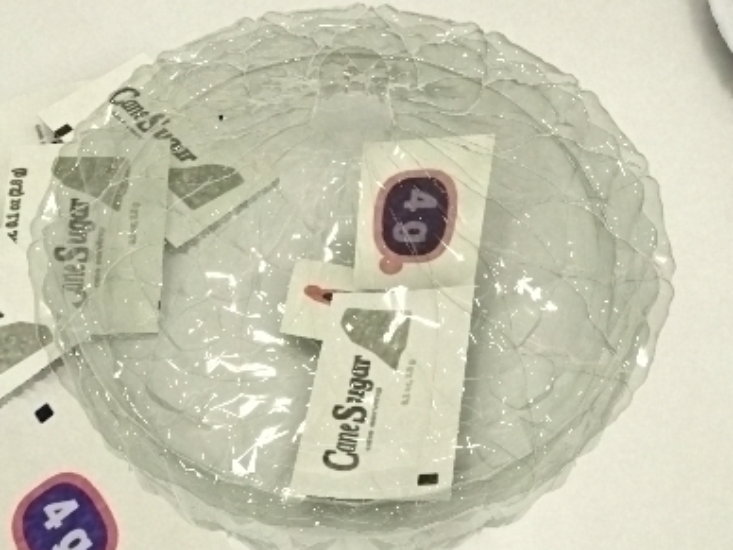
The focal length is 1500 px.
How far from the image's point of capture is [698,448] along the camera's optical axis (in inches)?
13.48

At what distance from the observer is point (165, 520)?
0.328 metres

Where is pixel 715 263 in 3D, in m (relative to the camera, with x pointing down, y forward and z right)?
(-0.003, 0.372, 0.086)

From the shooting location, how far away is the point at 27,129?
1.285ft

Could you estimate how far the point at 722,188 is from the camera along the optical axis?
386mm

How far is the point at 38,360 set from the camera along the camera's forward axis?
13.72 inches

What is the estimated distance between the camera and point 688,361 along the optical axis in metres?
0.356

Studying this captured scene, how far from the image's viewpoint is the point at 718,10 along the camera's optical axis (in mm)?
407

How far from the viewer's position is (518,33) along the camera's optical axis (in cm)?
41.7

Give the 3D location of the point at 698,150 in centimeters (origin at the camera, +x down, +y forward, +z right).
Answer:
(-3.3, 39.3, 8.7)
